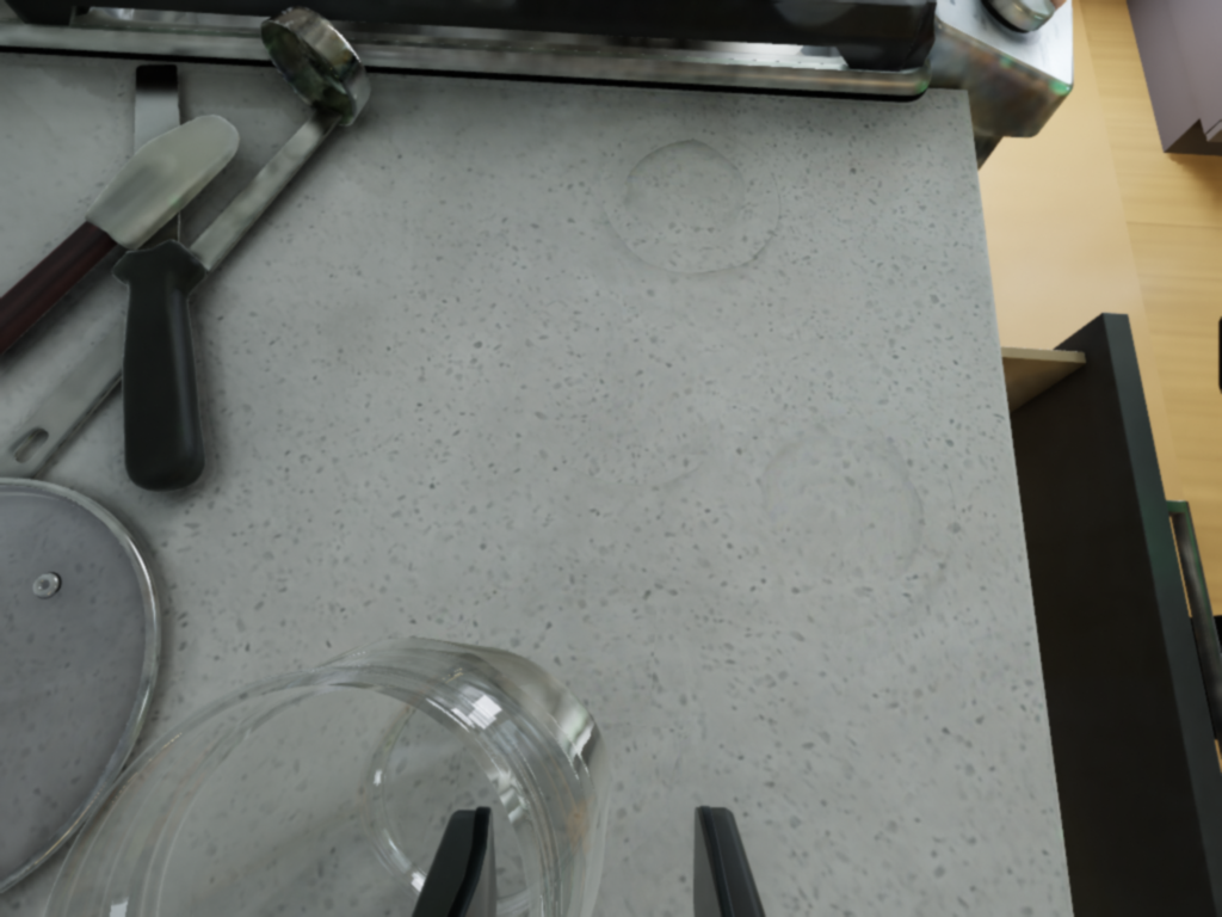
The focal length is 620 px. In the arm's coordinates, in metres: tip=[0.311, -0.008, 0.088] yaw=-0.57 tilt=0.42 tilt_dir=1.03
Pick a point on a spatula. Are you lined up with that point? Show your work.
Spatula: at (156, 180)
Spot straight below the gripper: (600, 804)
Gap right in the picture ≈ -0.237 m
Gap up in the picture ≈ 0.273 m
Picture right, in the arm's axes = (cos(yaw), sin(yaw)) = (cos(-0.57), sin(-0.57)) = (0.842, -0.540)
Picture up, in the arm's axes = (-sin(yaw), cos(yaw)) = (0.540, 0.842)
Move = gap right × picture right + gap up × picture up = -0.237 × (0.842, -0.540) + 0.273 × (0.540, 0.842) = (-0.052, 0.358) m
New position = tip + move = (0.311, -0.008) + (-0.052, 0.358) = (0.259, 0.350) m
Distance to move = √((-0.052)² + 0.358²) = 0.362 m
Lined up (within 0.02 m)? 0.362 ≥ 0.02, so no
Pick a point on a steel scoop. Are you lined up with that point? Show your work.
Steel scoop: at (339, 77)
Spot straight below the gripper: (600, 804)
Gap right in the picture ≈ -0.138 m
Gap up in the picture ≈ 0.320 m
Picture right, in the arm's axes = (cos(yaw), sin(yaw)) = (cos(-0.57), sin(-0.57)) = (0.842, -0.540)
Picture up, in the arm's axes = (-sin(yaw), cos(yaw)) = (0.540, 0.842)
Move = gap right × picture right + gap up × picture up = -0.138 × (0.842, -0.540) + 0.320 × (0.540, 0.842) = (0.057, 0.344) m
New position = tip + move = (0.311, -0.008) + (0.057, 0.344) = (0.368, 0.336) m
Distance to move = √(0.057² + 0.344²) = 0.349 m
Lined up (within 0.02 m)? 0.349 ≥ 0.02, so no
